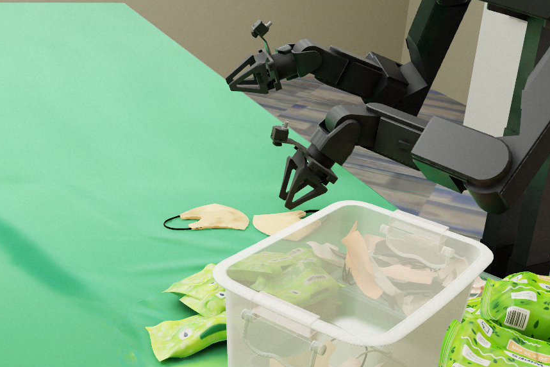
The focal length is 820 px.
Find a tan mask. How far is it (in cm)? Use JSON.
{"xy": [216, 215], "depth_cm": 148.3}
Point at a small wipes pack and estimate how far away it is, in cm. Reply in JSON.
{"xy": [218, 307], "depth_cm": 114.6}
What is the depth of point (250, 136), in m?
1.915
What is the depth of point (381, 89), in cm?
183.1
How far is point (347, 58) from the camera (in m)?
1.749
